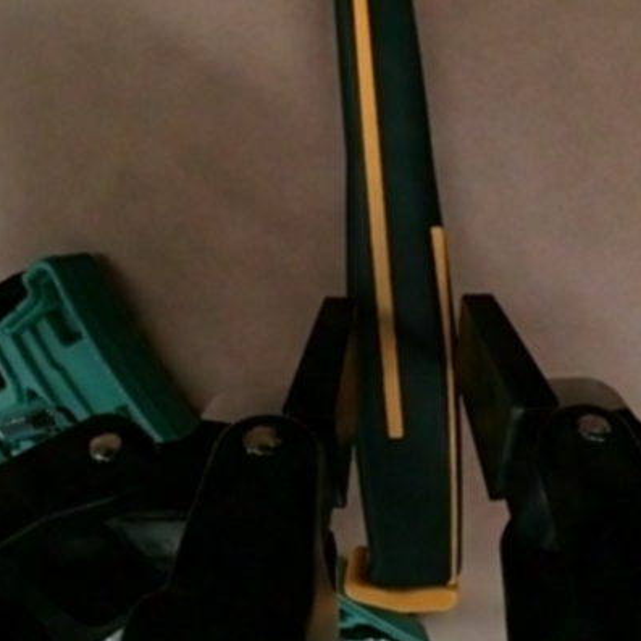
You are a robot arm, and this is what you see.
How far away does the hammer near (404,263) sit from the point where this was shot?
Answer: 0.082 m.
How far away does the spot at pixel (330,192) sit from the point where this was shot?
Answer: 0.137 m.
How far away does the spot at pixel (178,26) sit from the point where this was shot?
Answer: 0.114 m.
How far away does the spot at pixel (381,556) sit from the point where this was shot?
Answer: 0.100 m.
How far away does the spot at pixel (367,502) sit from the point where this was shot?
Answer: 0.097 m.
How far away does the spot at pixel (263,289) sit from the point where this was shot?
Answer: 0.161 m.
